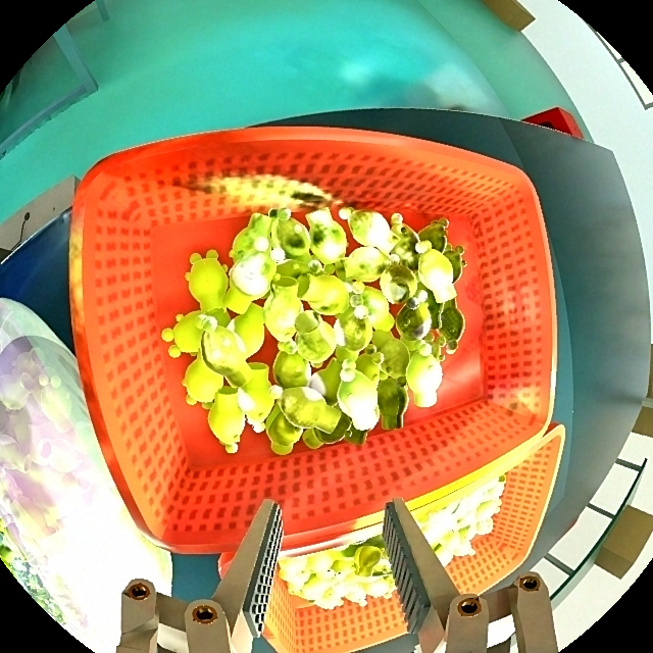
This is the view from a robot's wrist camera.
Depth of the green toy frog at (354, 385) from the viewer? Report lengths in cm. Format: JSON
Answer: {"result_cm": 19.8}
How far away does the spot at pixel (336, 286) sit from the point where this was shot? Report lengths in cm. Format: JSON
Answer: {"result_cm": 20.8}
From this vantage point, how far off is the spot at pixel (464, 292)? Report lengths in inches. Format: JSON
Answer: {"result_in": 11.2}
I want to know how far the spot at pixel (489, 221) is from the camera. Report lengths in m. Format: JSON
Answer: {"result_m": 0.257}
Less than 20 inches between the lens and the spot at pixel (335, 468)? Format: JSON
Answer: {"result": true}
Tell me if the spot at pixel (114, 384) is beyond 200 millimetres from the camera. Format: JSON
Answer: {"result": false}
